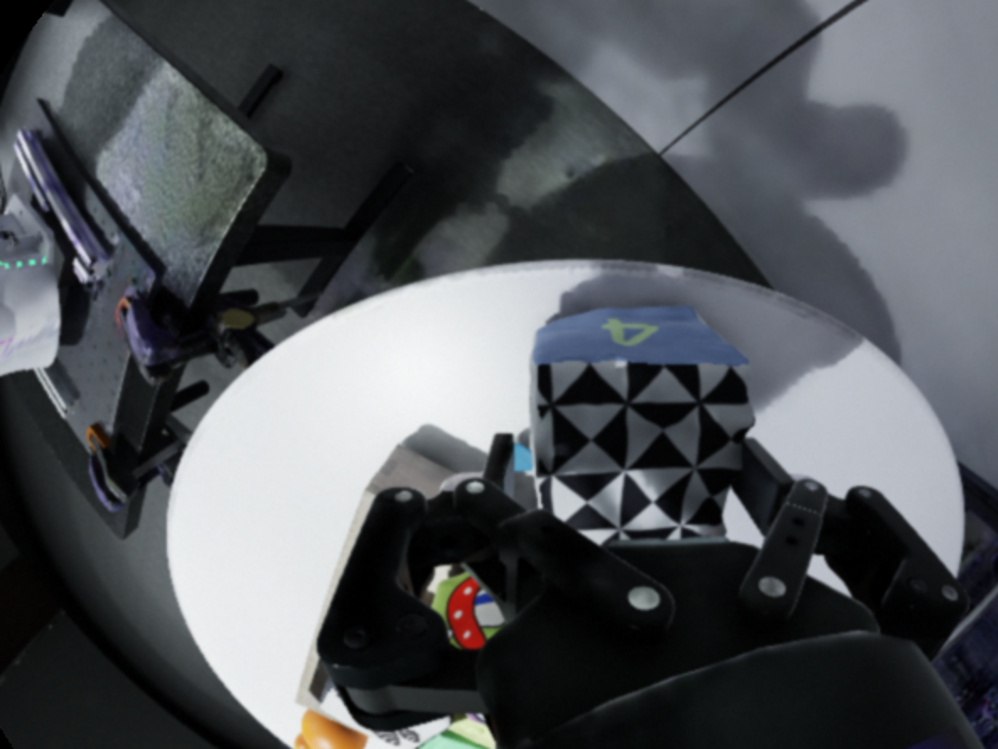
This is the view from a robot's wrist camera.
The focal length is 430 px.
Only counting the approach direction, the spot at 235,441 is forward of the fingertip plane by 2.5 in.
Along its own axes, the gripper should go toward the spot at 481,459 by 2.7 in to the left and 1.6 in down.
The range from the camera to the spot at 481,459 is 9.6 in.
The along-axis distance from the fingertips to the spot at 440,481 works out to 1.8 in.
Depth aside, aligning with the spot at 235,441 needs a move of 9.7 in to the left and 1.4 in down.
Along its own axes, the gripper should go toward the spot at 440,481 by 3.5 in to the left and 1.8 in down.
